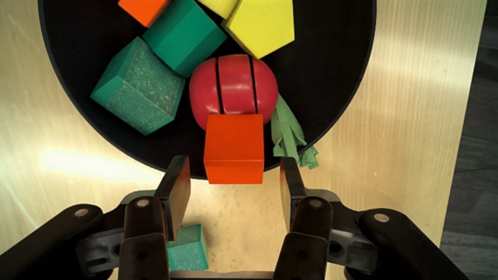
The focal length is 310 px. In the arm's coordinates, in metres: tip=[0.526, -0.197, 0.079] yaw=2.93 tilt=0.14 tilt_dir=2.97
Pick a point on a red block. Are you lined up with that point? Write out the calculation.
Red block: pixel (244, 137)
Where the gripper would land: (233, 161)
Error right in the picture ≈ 0.006 m
Error up in the picture ≈ 0.009 m
Picture right, in the arm's axes = (cos(yaw), sin(yaw)) = (cos(2.93), sin(2.93)) = (-0.978, 0.210)
Picture up, in the arm's axes = (-sin(yaw), cos(yaw)) = (-0.210, -0.978)
Move = error right × picture right + error up × picture up = 0.006 × (-0.978, 0.210) + 0.009 × (-0.210, -0.978) = (-0.008, -0.008) m
New position = tip + move = (0.526, -0.197) + (-0.008, -0.008) = (0.518, -0.205) m
Length of the move = √((-0.008)² + (-0.008)²) = 0.011 m
Lined up (within 0.02 m)? 0.011 < 0.02, so yes
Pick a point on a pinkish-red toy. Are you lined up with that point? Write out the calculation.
Pinkish-red toy: pixel (203, 85)
Where the gripper would land: (233, 161)
Error right in the picture ≈ -0.014 m
Error up in the picture ≈ 0.033 m
Picture right, in the arm's axes = (cos(yaw), sin(yaw)) = (cos(2.93), sin(2.93)) = (-0.978, 0.210)
Picture up, in the arm's axes = (-sin(yaw), cos(yaw)) = (-0.210, -0.978)
Move = error right × picture right + error up × picture up = -0.014 × (-0.978, 0.210) + 0.033 × (-0.210, -0.978) = (0.007, -0.035) m
New position = tip + move = (0.526, -0.197) + (0.007, -0.035) = (0.533, -0.232) m
Length of the move = √(0.007² + (-0.035)²) = 0.036 m
Lined up (within 0.02 m)? 0.036 ≥ 0.02, so no
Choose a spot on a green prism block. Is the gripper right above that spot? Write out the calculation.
Green prism block: pixel (173, 29)
Where the gripper would land: (233, 161)
Error right in the picture ≈ -0.030 m
Error up in the picture ≈ 0.064 m
Picture right, in the arm's axes = (cos(yaw), sin(yaw)) = (cos(2.93), sin(2.93)) = (-0.978, 0.210)
Picture up, in the arm's axes = (-sin(yaw), cos(yaw)) = (-0.210, -0.978)
Move = error right × picture right + error up × picture up = -0.030 × (-0.978, 0.210) + 0.064 × (-0.210, -0.978) = (0.016, -0.069) m
New position = tip + move = (0.526, -0.197) + (0.016, -0.069) = (0.542, -0.266) m
Length of the move = √(0.016² + (-0.069)²) = 0.071 m
Lined up (within 0.02 m)? 0.071 ≥ 0.02, so no
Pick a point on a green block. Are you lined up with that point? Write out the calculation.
Green block: pixel (138, 96)
Where the gripper would land: (233, 161)
Error right in the picture ≈ -0.049 m
Error up in the picture ≈ 0.030 m
Picture right, in the arm's axes = (cos(yaw), sin(yaw)) = (cos(2.93), sin(2.93)) = (-0.978, 0.210)
Picture up, in the arm's axes = (-sin(yaw), cos(yaw)) = (-0.210, -0.978)
Move = error right × picture right + error up × picture up = -0.049 × (-0.978, 0.210) + 0.030 × (-0.210, -0.978) = (0.042, -0.040) m
New position = tip + move = (0.526, -0.197) + (0.042, -0.040) = (0.568, -0.237) m
Length of the move = √(0.042² + (-0.040)²) = 0.058 m
Lined up (within 0.02 m)? 0.058 ≥ 0.02, so no
